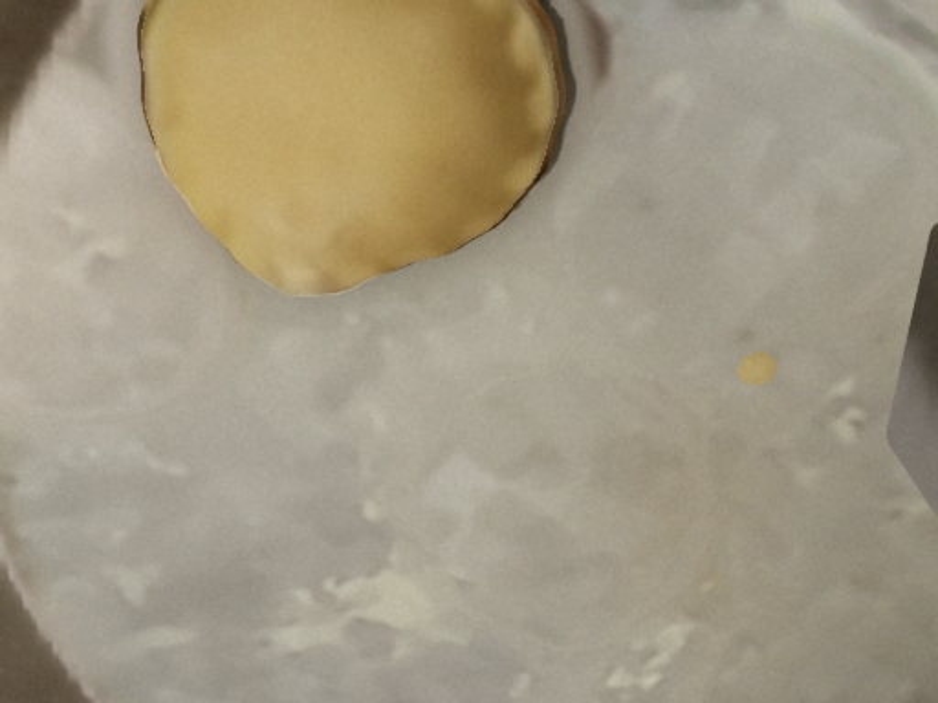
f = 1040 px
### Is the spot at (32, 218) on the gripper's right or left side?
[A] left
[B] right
A

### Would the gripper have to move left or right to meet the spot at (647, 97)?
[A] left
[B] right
B

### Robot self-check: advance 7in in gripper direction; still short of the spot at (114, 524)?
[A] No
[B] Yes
A

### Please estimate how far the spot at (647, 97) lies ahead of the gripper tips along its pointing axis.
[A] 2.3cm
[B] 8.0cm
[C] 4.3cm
B

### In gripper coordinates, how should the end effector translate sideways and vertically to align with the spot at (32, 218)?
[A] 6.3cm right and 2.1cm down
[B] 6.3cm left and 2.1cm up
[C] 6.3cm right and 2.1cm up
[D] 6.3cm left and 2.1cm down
D

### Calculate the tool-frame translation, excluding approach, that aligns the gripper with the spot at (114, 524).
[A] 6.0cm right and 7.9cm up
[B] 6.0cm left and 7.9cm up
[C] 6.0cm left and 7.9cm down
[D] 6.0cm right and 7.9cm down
C

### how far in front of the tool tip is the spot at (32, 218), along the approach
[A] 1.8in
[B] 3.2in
B

